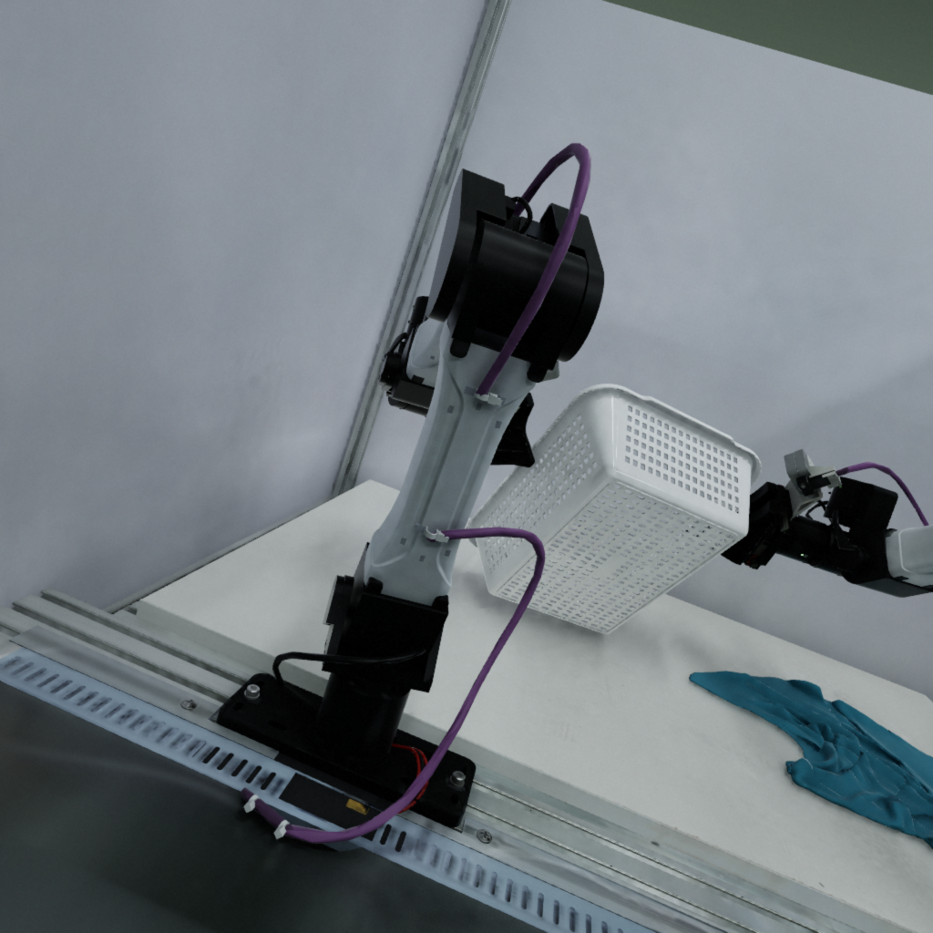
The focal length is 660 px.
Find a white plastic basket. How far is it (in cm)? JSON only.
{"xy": [611, 427], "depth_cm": 72.2}
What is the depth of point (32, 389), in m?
0.500
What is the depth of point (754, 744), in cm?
77.6
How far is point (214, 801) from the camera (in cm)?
42.6
